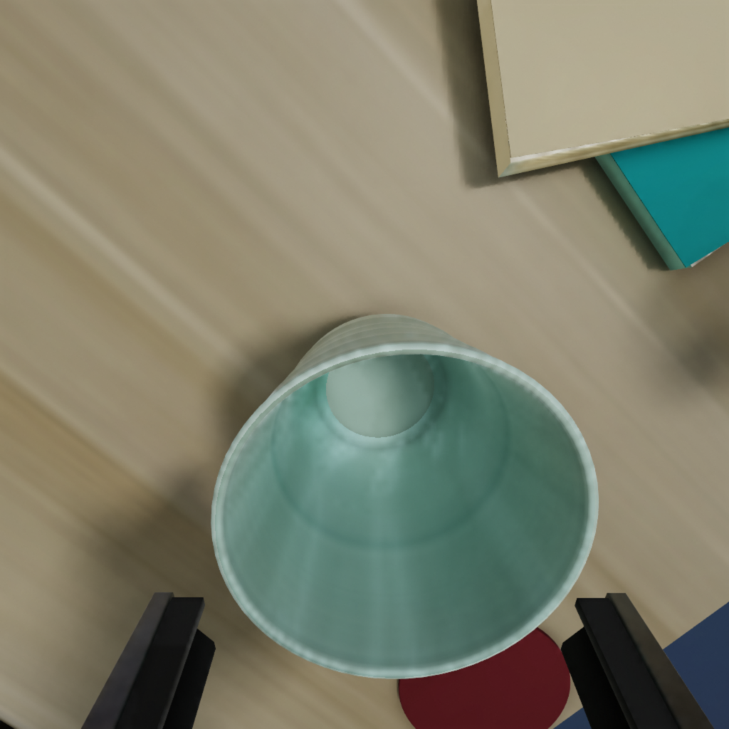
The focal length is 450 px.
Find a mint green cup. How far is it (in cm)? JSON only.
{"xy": [421, 446], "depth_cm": 19.6}
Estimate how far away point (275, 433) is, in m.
0.140
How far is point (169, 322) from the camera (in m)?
0.194
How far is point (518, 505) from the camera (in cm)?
12.5
